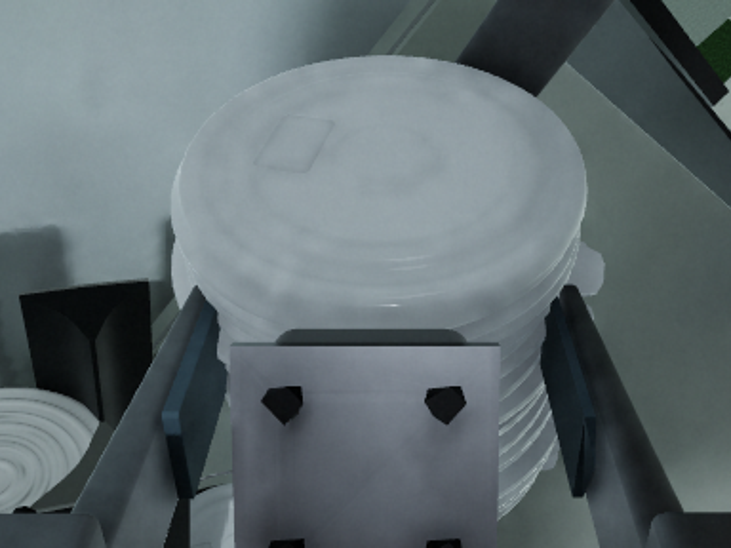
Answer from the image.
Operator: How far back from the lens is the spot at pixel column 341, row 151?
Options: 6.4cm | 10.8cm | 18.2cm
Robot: 18.2cm
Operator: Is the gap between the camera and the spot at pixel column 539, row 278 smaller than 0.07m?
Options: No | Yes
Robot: No
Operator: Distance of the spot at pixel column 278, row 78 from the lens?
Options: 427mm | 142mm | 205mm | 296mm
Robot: 205mm
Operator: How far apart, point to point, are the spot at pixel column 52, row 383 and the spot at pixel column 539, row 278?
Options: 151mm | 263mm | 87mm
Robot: 263mm
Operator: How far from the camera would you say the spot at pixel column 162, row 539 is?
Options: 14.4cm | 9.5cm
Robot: 14.4cm
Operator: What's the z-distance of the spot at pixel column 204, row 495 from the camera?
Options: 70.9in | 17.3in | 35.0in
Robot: 17.3in
